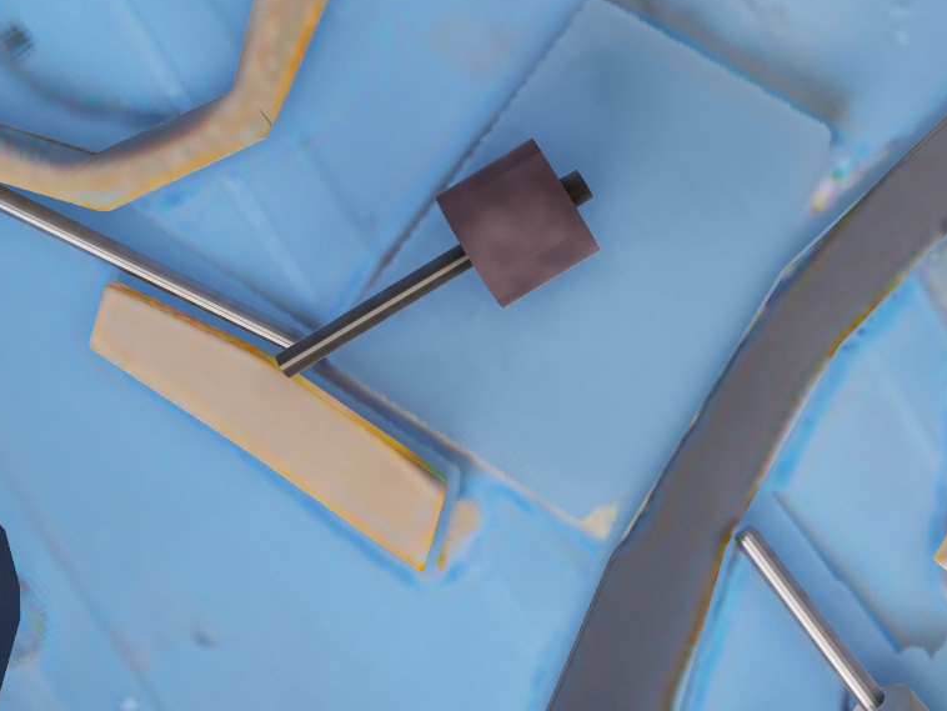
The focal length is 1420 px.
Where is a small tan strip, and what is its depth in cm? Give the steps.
Pixel: (205, 361)
Endpoints: (101, 298), (437, 525)
Size in the image = sqrt((437 - 101)**2 + (525 - 298)**2) = 405 px
True size ~ 4.8 cm
Depth = focal length * true size / size in the image = 1420 * 4.8 / 405 = 16.8 cm
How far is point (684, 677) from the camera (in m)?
0.172
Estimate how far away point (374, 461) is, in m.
0.169
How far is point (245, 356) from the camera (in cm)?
16.9
